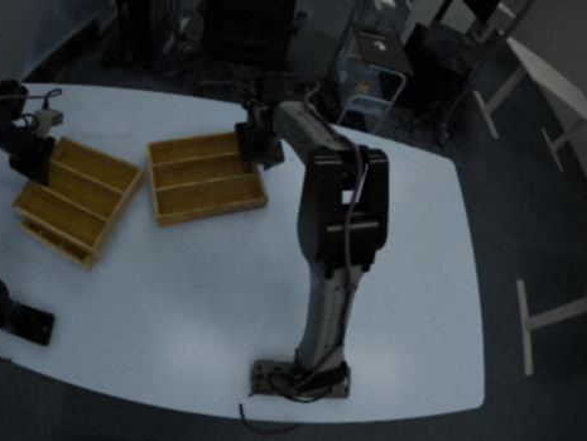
- What's the camera's distance to the office chair @ x=235, y=9?
- About 48.9 inches
- distance camera the wooden utensil box @ x=212, y=163
- About 29.7 inches
- Which of the trolley @ x=376, y=58 and the point at x=28, y=145 is the camera farther from?
- The trolley @ x=376, y=58
- How far off is the point at x=126, y=171 from whoever took this picture?
- About 25.4 inches
- Tell me: the point at x=292, y=106 or the point at x=131, y=0, which is nearer the camera?
- The point at x=292, y=106
- Calculate the distance from the point at x=153, y=36 to the wooden utensil box @ x=212, y=163.
- About 61.1 inches
- Work out whether the point at x=309, y=157 or the point at x=153, y=36 is the more distant one.
- The point at x=153, y=36
- In this picture, how far from the camera is the point at x=211, y=42?
- About 54.8 inches
